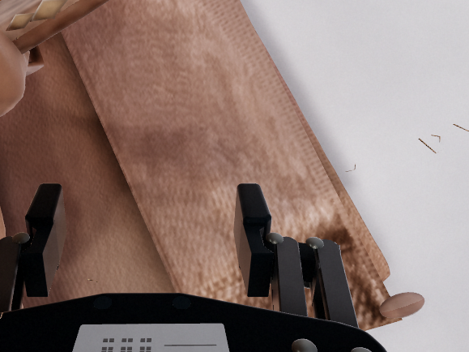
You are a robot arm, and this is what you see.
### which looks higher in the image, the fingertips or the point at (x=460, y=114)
The point at (x=460, y=114).

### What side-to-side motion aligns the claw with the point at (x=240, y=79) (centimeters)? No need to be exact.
4 cm right.

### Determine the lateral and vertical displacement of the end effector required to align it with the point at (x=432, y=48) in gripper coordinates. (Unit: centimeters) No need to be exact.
13 cm right, 2 cm up.

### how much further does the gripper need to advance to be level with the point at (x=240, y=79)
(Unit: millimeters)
Around 65 mm.

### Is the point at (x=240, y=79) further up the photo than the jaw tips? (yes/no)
Yes.

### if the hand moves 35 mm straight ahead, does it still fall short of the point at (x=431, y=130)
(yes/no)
Yes.

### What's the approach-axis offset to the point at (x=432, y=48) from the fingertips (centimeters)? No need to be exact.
Around 11 cm.

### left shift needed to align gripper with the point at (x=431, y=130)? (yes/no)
No.

